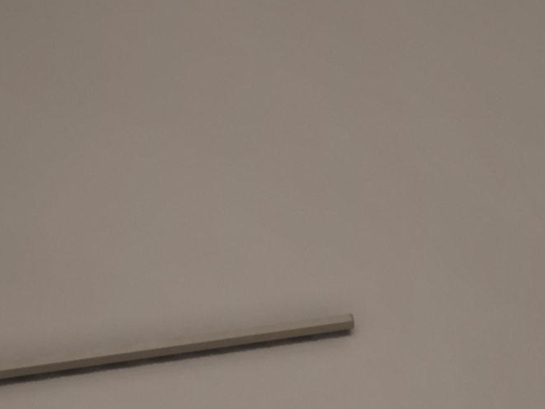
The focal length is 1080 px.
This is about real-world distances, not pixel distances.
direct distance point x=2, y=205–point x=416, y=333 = 0.067m.
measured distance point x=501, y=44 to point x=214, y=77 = 0.053m.
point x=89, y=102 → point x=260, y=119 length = 0.029m.
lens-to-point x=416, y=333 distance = 0.161m.
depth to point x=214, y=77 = 0.189m.
